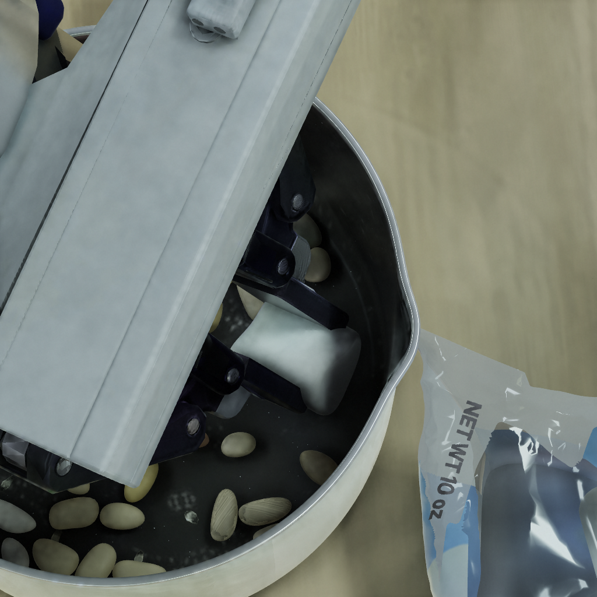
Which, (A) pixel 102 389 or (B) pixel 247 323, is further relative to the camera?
(B) pixel 247 323

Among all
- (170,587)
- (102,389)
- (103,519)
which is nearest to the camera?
(102,389)

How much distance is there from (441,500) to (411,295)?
0.193ft

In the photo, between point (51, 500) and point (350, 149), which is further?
point (51, 500)

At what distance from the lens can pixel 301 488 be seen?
0.564 meters

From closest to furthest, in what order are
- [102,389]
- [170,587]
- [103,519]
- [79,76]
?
[102,389], [79,76], [170,587], [103,519]

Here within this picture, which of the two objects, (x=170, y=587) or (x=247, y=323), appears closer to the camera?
(x=170, y=587)

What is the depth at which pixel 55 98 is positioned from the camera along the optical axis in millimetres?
382

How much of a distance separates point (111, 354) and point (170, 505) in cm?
21.7

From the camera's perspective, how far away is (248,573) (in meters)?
0.509

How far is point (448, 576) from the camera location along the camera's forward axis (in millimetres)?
504

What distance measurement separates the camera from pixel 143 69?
36.5cm

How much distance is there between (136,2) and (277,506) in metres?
0.223

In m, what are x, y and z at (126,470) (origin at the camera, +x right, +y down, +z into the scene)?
(-0.034, 0.034, 0.357)

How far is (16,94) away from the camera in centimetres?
38.2

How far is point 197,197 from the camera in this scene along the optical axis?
356mm

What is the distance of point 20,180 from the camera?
0.378 meters

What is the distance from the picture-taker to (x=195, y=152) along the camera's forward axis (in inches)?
14.10

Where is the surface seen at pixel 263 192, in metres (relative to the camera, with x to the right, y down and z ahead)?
(-0.007, -0.022, 0.372)

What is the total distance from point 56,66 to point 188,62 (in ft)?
0.192

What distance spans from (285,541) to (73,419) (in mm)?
159

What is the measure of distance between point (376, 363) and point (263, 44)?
8.97 inches

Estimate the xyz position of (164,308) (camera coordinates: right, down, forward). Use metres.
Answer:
(-0.026, 0.002, 0.352)
